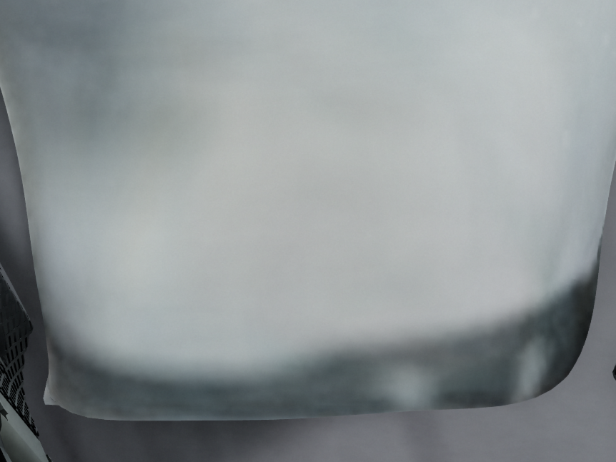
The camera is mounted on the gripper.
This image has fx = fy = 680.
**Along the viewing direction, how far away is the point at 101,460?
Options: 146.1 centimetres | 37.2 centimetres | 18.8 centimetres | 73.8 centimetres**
18.8 centimetres

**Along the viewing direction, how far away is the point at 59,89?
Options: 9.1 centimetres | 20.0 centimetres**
9.1 centimetres

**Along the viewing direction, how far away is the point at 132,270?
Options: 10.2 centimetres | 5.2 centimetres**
10.2 centimetres

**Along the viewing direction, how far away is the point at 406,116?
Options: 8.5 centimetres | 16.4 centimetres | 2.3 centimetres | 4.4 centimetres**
8.5 centimetres

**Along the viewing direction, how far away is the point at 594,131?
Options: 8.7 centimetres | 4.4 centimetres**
8.7 centimetres

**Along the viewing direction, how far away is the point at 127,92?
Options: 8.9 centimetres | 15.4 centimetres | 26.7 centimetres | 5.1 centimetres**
8.9 centimetres

